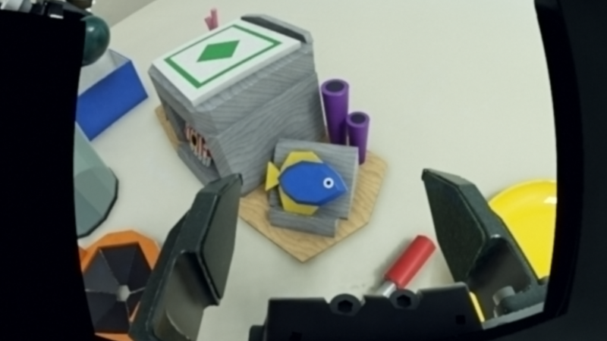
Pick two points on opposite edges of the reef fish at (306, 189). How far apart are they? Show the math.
Real size ≈ 4.5 cm
Edge pixels: (287, 158), (318, 207)
Size in pixels = √((318 − 287)² + (207 − 158)²) = 58 px
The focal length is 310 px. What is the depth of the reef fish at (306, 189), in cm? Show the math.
Distance from the camera = focal length × real size ÷ size in pixels = 310 × 4.5 ÷ 58 = 24.1 cm
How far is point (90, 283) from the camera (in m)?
0.19
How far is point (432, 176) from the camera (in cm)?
11.6
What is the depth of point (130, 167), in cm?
31.8
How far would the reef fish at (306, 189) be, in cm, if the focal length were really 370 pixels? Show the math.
Distance from the camera = focal length × real size ÷ size in pixels = 370 × 4.5 ÷ 58 = 28.7 cm
